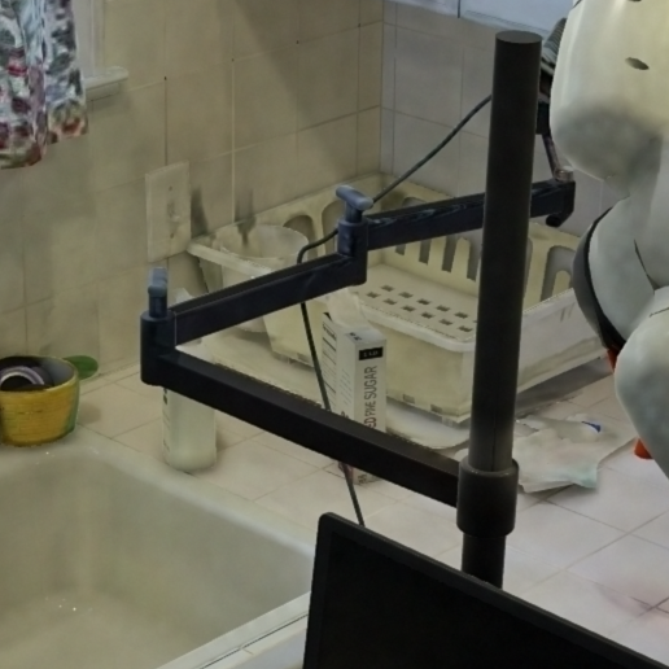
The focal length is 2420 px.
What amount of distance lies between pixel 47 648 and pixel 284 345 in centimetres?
47.5

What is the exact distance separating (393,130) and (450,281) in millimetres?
211

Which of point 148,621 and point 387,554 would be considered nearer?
point 387,554

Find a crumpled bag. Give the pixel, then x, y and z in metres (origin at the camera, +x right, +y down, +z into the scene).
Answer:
(567, 459), at (0.259, 0.139, 2.689)

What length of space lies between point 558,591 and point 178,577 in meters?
0.457

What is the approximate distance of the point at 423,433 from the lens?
8.981ft

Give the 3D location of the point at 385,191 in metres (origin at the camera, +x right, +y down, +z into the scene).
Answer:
(0.041, -0.114, 1.930)

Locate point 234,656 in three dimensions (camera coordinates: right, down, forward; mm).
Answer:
(-95, 305, 2287)

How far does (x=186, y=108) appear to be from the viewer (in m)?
2.864

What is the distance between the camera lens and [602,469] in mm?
2668

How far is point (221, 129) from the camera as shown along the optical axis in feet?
9.572

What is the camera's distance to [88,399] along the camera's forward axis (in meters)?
2.820

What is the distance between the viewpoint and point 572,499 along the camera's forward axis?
2599mm

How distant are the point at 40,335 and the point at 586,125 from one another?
1.303m

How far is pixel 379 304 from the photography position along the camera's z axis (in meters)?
3.050

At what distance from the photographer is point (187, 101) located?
112.68 inches

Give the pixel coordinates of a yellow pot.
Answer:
[18,422]

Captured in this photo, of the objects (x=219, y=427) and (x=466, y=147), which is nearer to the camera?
(x=219, y=427)

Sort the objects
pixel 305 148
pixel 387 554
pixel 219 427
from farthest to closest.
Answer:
pixel 305 148, pixel 219 427, pixel 387 554
